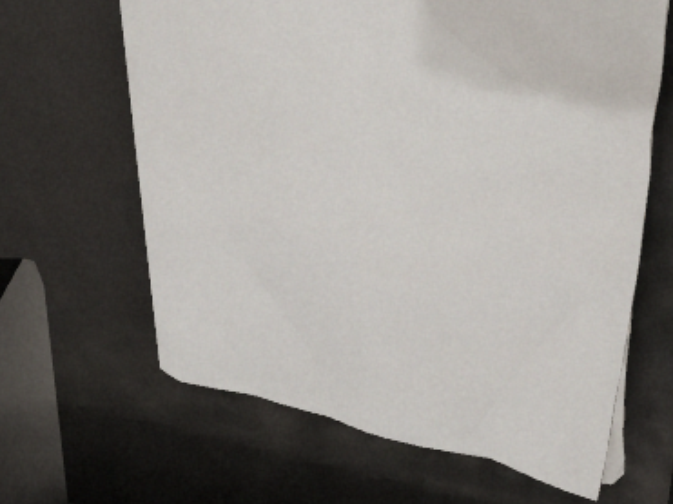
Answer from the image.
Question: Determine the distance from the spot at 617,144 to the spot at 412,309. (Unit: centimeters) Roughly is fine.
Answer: About 4 centimeters.

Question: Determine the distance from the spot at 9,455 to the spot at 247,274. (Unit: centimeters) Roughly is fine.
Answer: About 12 centimeters.

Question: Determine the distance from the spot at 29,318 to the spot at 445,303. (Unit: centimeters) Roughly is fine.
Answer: About 10 centimeters.

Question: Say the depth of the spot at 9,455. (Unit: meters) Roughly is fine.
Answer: Looks like 0.07 meters.

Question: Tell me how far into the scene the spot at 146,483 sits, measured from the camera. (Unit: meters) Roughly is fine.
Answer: The depth is 0.22 meters.

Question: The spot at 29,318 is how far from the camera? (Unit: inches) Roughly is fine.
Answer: 3 inches, roughly.

